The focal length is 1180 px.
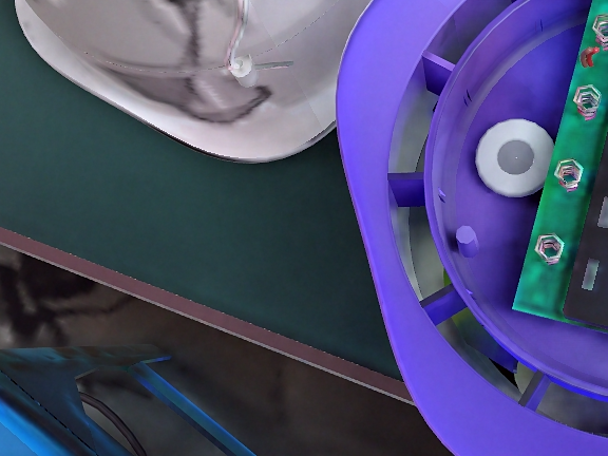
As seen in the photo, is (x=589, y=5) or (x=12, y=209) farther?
(x=12, y=209)

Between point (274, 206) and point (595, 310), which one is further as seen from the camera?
point (274, 206)

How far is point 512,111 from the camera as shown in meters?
0.302

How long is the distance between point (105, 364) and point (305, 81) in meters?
0.625

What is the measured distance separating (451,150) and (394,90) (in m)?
0.025

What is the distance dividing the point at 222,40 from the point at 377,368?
114mm

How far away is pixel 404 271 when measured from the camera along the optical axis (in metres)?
0.278

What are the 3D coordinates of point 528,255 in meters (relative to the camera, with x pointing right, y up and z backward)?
(0.052, -0.007, -0.274)

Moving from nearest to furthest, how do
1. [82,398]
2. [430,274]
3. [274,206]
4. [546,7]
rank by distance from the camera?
[546,7]
[430,274]
[274,206]
[82,398]

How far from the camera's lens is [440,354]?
0.889 feet

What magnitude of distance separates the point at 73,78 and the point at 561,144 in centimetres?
19.6

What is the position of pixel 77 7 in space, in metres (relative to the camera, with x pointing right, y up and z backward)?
(-0.063, 0.061, -0.329)

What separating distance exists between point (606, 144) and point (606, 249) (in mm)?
25

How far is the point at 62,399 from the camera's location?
804 mm

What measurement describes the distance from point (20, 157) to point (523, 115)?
191 mm

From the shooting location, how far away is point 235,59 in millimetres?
347

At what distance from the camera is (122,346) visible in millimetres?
1074

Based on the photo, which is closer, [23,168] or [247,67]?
[247,67]

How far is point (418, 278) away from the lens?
0.327 metres

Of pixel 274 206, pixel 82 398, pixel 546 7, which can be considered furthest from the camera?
pixel 82 398

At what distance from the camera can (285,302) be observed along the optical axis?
382mm

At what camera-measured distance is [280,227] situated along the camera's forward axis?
38.8 cm

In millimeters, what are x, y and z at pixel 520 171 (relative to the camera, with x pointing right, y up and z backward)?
(54, 14, -293)
